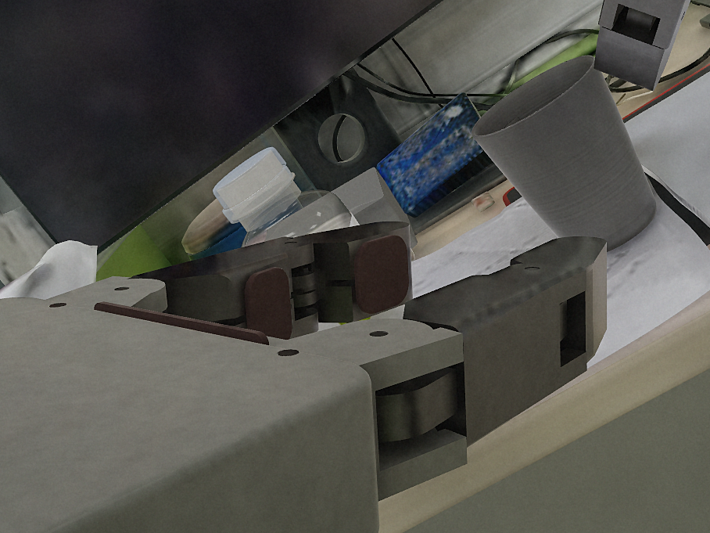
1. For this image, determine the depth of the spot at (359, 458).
The camera is 20.7 cm from the spot at (359, 458).
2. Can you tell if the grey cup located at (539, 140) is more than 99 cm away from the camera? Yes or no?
no
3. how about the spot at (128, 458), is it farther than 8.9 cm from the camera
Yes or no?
yes
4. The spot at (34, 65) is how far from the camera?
The camera is 80.2 cm from the spot at (34, 65).
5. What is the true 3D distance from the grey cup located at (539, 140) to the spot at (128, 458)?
Around 41.1 cm.
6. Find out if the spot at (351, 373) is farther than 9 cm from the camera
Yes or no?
yes
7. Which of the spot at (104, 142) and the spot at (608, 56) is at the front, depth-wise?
The spot at (608, 56) is nearer the lens.
